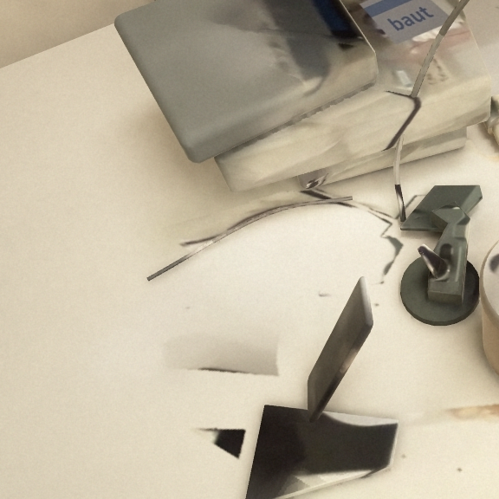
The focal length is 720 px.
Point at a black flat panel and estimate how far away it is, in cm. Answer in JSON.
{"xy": [286, 458], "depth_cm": 56.0}
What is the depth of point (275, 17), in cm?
62.0
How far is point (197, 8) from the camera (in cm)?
64.6
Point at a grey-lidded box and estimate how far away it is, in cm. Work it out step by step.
Location: (279, 69)
Opposite edges: (151, 92), (342, 2)
Apparent span = sqrt((342 - 151)**2 + (92 - 2)**2) = 211 px
Physical span ~ 18.0 cm
Depth = focal length * physical span / apparent span = 720 * 18.0 / 211 = 61.4 cm
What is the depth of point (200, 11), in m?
0.643
